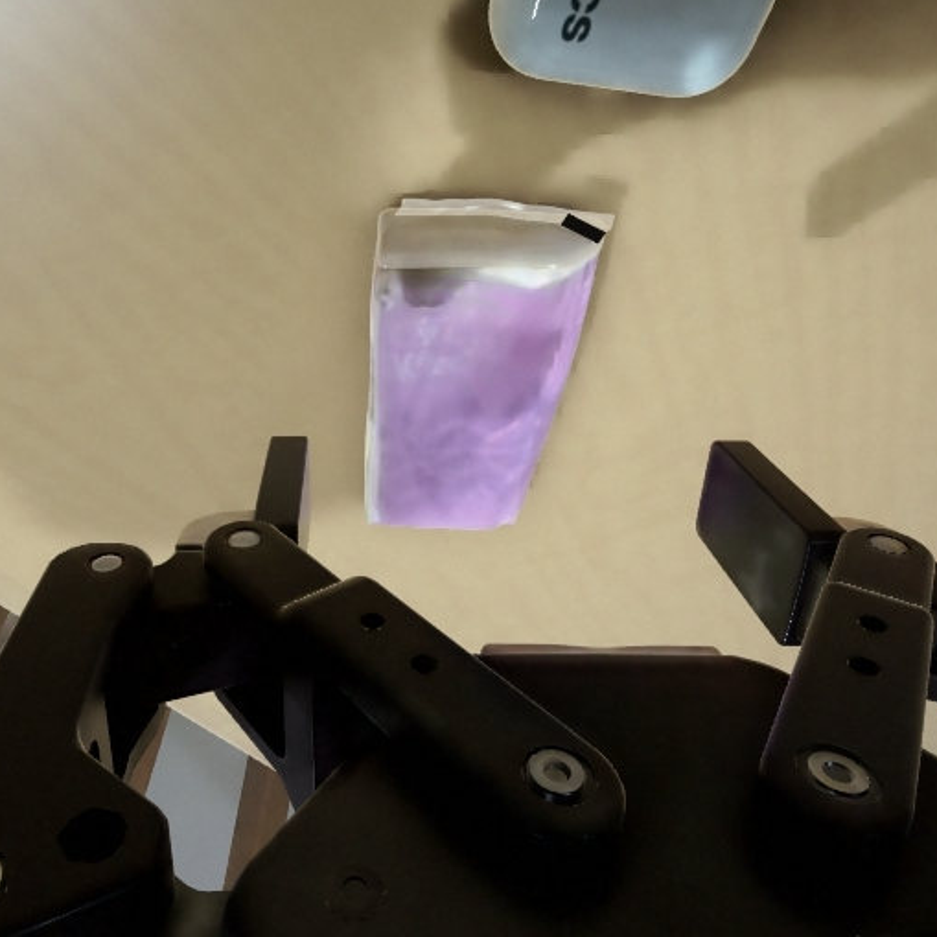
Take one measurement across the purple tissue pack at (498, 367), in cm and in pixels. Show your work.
Actual size ≈ 5.6 cm
Opposite edges: (370, 354), (568, 375)
Size in pixels = √((568 − 370)² + (375 − 354)²) = 199 px
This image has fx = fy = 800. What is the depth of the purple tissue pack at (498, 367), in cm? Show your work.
Depth = focal length × actual size ÷ size in pixels = 800 × 5.6 ÷ 199 = 22.5 cm
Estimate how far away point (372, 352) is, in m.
0.21
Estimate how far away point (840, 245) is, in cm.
20.9
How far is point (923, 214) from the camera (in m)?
0.20
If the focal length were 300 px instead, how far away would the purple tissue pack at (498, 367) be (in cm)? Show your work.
Depth = focal length × actual size ÷ size in pixels = 300 × 5.6 ÷ 199 = 8.4 cm
